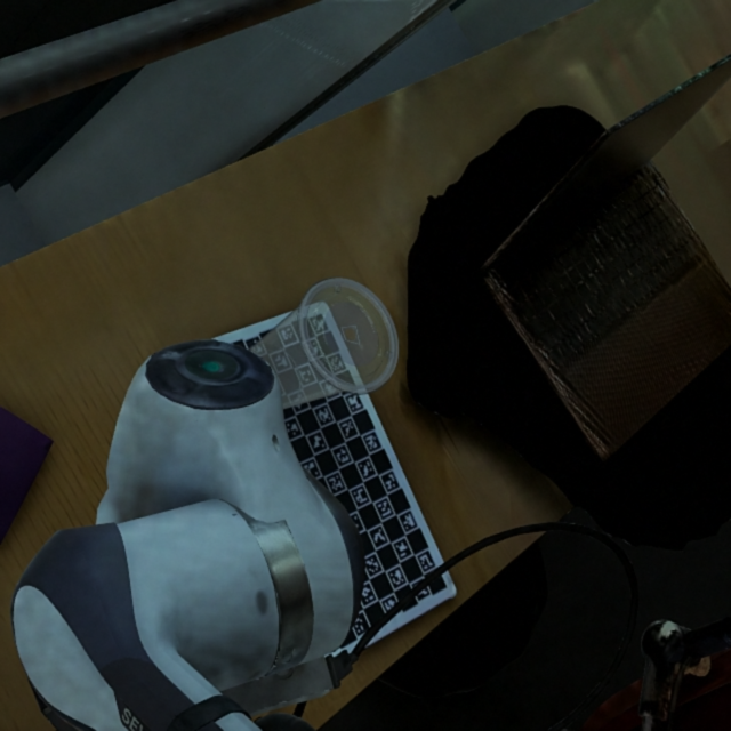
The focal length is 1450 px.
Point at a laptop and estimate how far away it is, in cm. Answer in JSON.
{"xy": [657, 295], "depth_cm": 157.8}
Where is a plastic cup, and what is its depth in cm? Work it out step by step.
Location: (323, 328)
Edge pixels: (320, 281), (375, 391)
Size in the image = √((375 − 320)² + (391 − 281)²) = 123 px
Real size ≈ 10.1 cm
Distance = focal length × real size / size in the image = 1450 × 10.1 / 123 = 119.1 cm
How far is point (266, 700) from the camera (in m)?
0.842
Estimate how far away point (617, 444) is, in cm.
145.9
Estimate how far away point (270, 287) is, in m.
1.325
